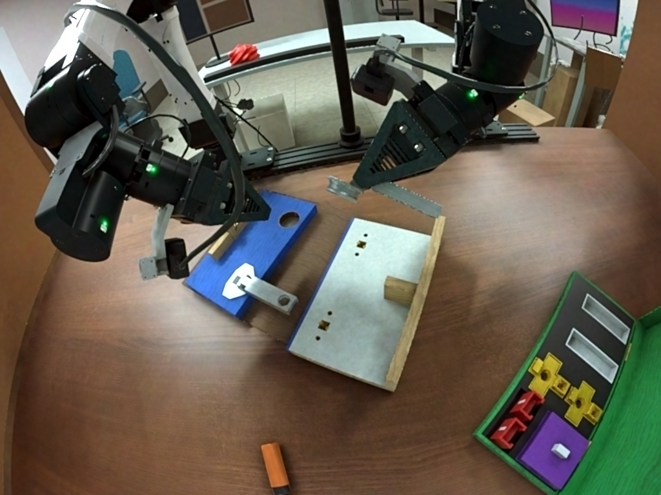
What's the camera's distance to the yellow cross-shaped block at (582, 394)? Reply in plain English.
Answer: The camera is separated from the yellow cross-shaped block at (582, 394) by 8.6 inches.
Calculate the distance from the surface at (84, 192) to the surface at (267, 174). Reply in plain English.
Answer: A string stretched from the surface at (84, 192) to the surface at (267, 174) would measure 16.0 inches.
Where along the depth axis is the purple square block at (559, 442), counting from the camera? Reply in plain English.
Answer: The camera's distance to the purple square block at (559, 442) comes out to 7.4 inches.
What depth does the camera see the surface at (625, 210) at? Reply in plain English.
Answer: The camera depth at the surface at (625, 210) is 14.5 inches.
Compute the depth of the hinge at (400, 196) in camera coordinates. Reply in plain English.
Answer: The distance from the camera to the hinge at (400, 196) is 10.1 inches.
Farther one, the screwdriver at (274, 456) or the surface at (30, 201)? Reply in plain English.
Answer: Checking the screwdriver at (274, 456) against the surface at (30, 201), the farther from the camera turns out to be the surface at (30, 201).
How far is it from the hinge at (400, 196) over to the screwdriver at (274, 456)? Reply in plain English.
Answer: From the hinge at (400, 196) to the screwdriver at (274, 456) it is 11.6 inches.
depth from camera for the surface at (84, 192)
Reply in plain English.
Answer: Looking through the camera, the surface at (84, 192) is about 6.5 inches away.
